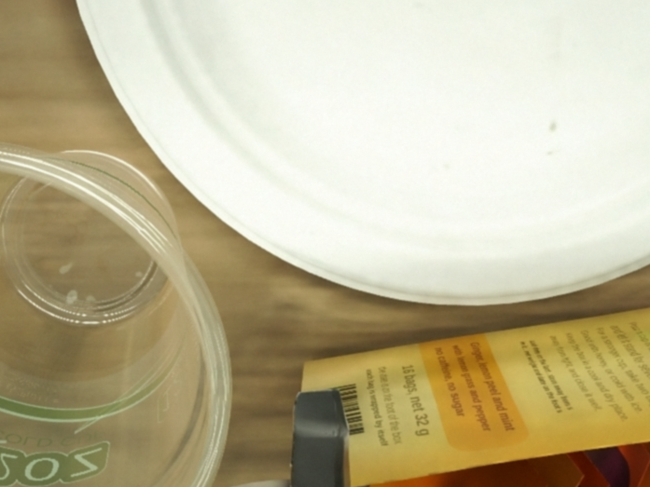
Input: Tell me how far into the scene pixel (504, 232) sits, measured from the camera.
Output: It's about 29.1 cm away.
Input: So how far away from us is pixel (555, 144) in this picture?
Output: It's about 29.8 cm away.
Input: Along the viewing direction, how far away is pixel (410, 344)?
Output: That's 31.6 cm.
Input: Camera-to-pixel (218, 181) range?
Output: The depth is 27.7 cm.
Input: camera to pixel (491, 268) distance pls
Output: 28.7 cm.
